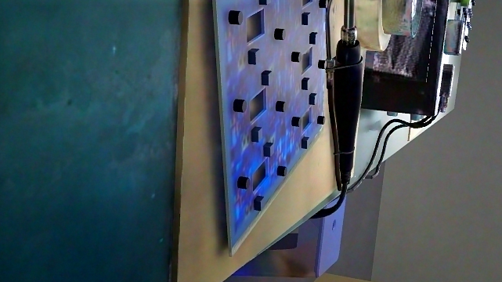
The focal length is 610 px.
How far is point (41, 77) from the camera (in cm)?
16.7
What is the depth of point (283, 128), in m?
0.347
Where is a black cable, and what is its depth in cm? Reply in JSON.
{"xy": [345, 185], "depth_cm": 52.2}
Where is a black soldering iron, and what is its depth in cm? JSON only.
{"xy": [350, 74], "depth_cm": 44.7}
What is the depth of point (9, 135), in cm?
15.8
